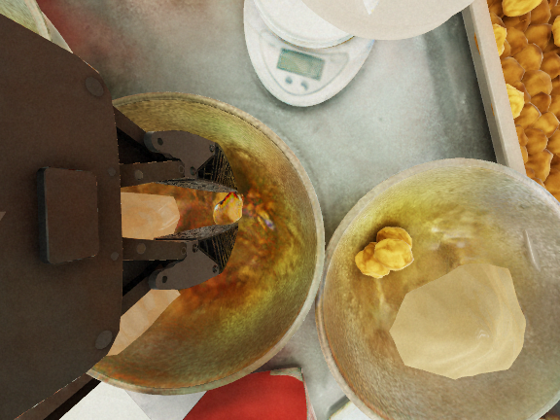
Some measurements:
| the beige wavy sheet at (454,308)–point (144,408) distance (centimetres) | 29.5 |
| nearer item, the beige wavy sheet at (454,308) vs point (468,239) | beige wavy sheet at (454,308) |
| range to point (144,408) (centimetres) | 25.3 |
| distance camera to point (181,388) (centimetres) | 16.8 |
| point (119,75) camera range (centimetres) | 24.8 |
